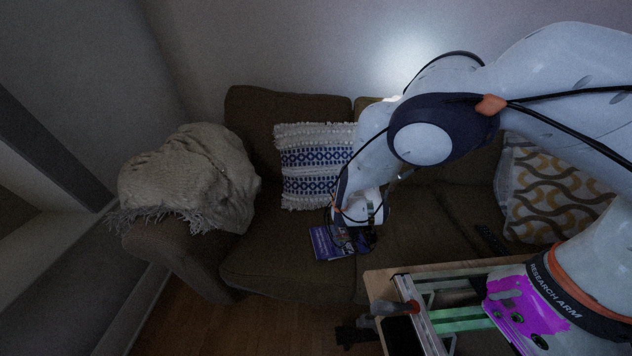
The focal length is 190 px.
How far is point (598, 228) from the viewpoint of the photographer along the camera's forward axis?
0.922 feet

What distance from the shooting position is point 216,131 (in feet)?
2.927

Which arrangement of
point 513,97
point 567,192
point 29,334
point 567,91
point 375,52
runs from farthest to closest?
point 375,52 > point 567,192 > point 29,334 > point 513,97 > point 567,91

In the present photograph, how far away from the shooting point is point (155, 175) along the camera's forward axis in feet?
2.179

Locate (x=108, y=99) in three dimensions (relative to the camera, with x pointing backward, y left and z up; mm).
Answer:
(-775, 854, 322)

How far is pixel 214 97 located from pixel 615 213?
4.990 feet

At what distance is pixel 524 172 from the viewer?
875 millimetres

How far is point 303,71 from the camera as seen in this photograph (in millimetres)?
1101

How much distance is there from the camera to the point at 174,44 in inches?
39.52

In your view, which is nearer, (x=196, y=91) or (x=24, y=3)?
(x=24, y=3)

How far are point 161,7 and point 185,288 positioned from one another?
146.0cm

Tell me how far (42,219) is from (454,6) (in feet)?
6.496

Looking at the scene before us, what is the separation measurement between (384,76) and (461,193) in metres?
0.810

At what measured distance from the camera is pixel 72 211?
2.396ft

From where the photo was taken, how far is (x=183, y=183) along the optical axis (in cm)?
67.8

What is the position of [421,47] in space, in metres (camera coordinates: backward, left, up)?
(-1.032, -0.580, 0.713)

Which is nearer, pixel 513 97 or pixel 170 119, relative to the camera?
pixel 513 97
